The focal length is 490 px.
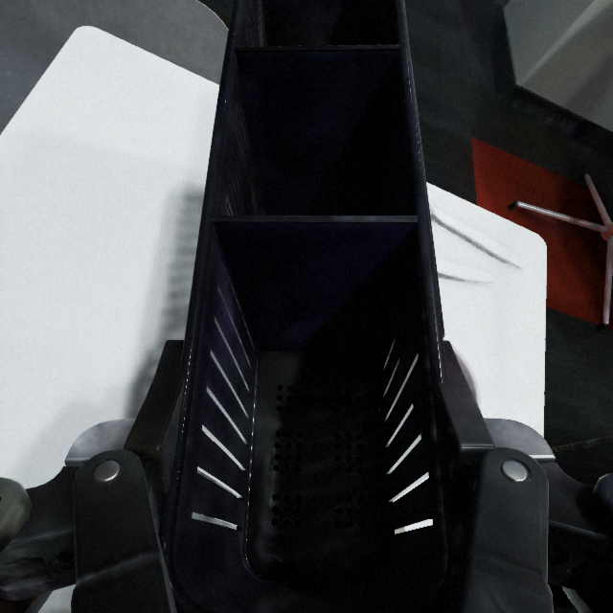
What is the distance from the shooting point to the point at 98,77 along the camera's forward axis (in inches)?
13.57

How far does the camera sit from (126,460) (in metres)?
0.089

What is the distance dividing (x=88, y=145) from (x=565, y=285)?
5.078 feet

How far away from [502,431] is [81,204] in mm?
279

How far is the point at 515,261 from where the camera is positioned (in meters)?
0.430

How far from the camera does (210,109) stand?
14.66 inches

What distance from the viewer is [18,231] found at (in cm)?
27.7

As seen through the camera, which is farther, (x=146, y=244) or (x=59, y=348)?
(x=146, y=244)

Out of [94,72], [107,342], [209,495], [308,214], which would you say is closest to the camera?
[209,495]

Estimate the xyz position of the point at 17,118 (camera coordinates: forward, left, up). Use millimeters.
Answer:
(307, 181, 118)

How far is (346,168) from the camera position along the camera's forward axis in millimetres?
215

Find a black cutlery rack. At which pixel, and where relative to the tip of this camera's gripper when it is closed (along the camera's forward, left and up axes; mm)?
(284, 281), offset (26, 8, 23)

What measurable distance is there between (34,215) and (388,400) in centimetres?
23.1

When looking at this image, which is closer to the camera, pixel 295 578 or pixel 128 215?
pixel 295 578

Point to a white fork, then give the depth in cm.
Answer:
(449,266), 39.1 cm

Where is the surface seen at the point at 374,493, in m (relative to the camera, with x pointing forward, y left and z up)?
(0.189, -0.026, -0.072)

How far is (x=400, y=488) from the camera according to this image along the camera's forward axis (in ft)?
0.502

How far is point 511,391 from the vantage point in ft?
1.209

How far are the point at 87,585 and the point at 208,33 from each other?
879 millimetres
